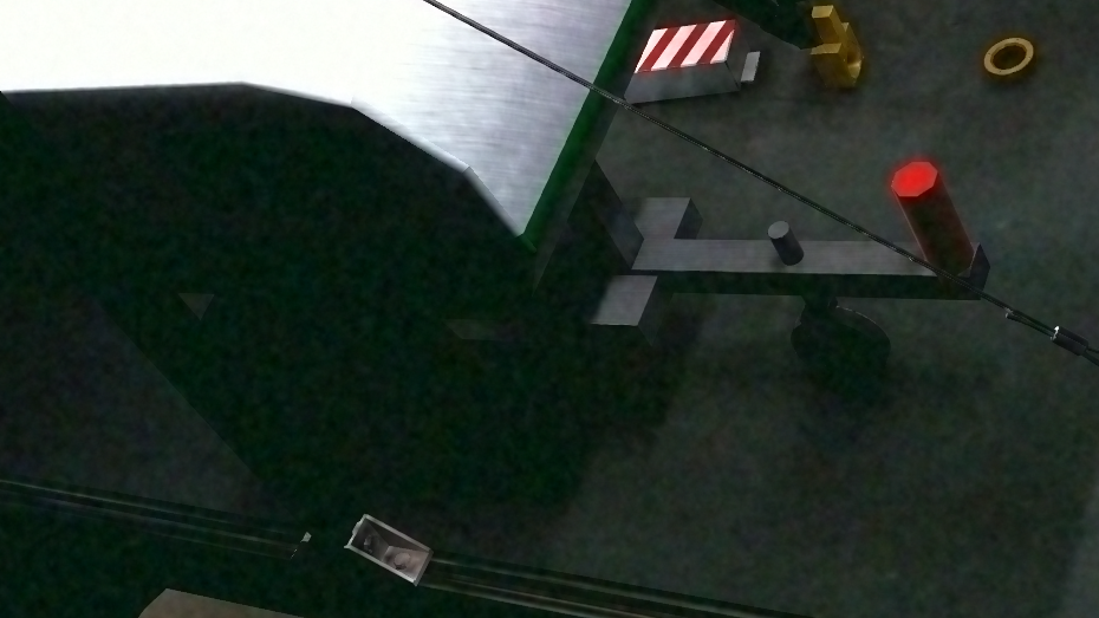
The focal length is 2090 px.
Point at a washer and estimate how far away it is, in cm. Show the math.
Position in the image: (1023, 45)
Opposite edges: (986, 71), (1033, 48)
Apparent size = √((1033 - 986)² + (71 - 48)²) = 52 px
Physical size ≈ 2.5 cm
Depth = focal length · physical size / apparent size = 2090 · 2.5 / 52 = 100.5 cm
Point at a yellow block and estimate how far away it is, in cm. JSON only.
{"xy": [838, 75], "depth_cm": 106.4}
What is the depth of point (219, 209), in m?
0.861
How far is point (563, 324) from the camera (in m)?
0.932
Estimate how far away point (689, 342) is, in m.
1.005
